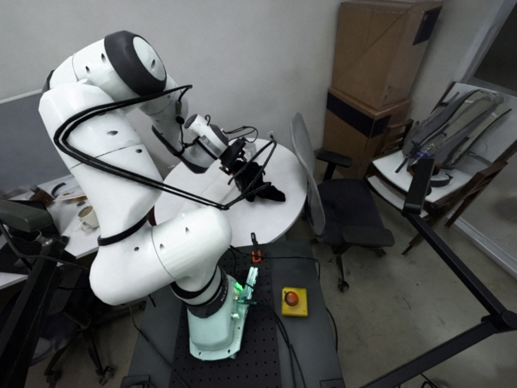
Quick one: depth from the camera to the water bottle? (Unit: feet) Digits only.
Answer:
4.0
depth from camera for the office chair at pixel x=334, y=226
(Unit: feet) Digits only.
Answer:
4.1
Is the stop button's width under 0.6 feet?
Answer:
yes
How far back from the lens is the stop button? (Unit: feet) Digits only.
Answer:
1.9
